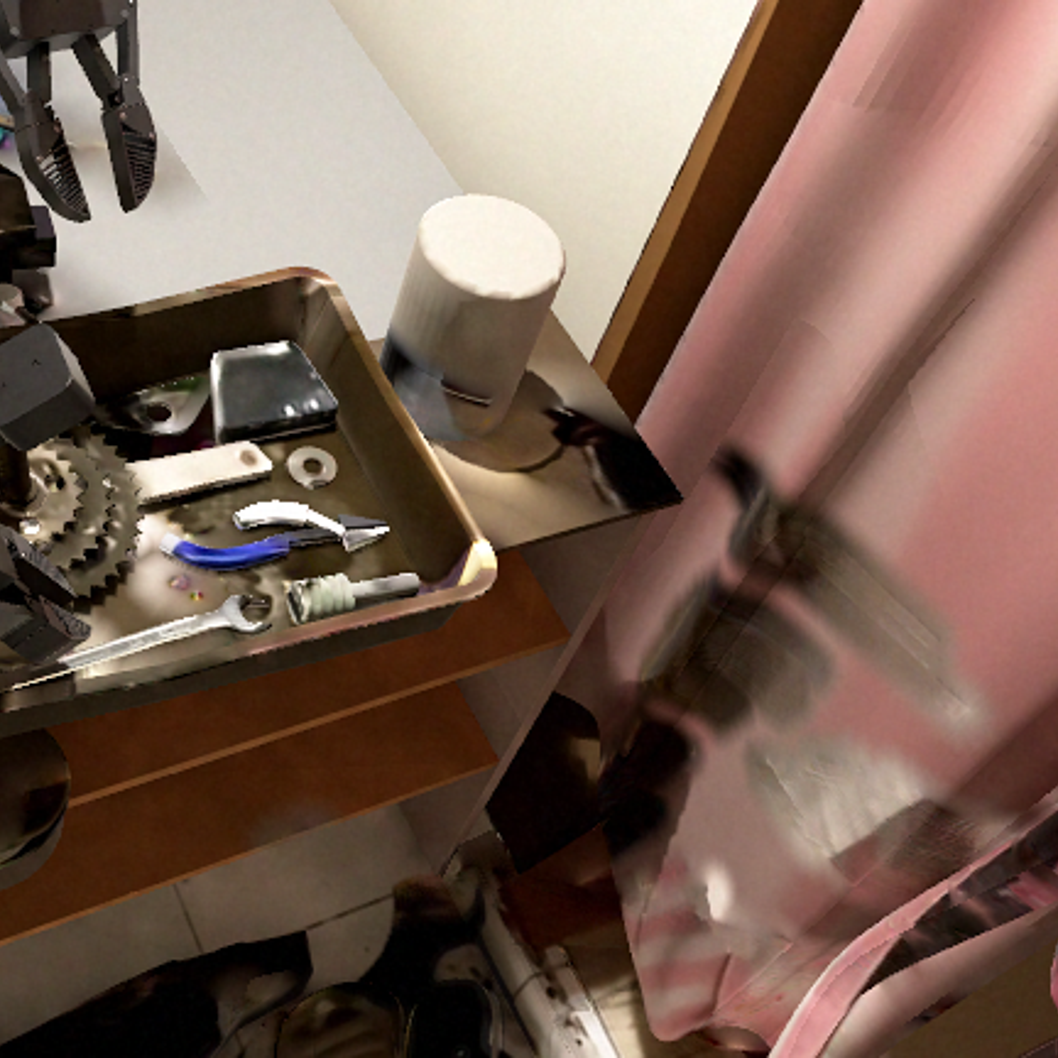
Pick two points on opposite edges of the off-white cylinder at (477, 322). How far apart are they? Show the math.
Actual span: about 10.7 cm
Endpoints: (399, 291), (534, 345)
Apparent span = sqrt((534 - 399)^2 + (345 - 291)^2) = 145 px
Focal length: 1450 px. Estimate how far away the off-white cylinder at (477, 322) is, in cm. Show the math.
Depth = focal length * actual span / apparent span = 1450 * 10.7 / 145 = 107.0 cm
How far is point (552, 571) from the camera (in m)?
1.302
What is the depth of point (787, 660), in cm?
121.1
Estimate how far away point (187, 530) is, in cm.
101.7
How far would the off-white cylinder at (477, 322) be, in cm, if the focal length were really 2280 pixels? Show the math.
Depth = focal length * actual span / apparent span = 2280 * 10.7 / 145 = 168.2 cm
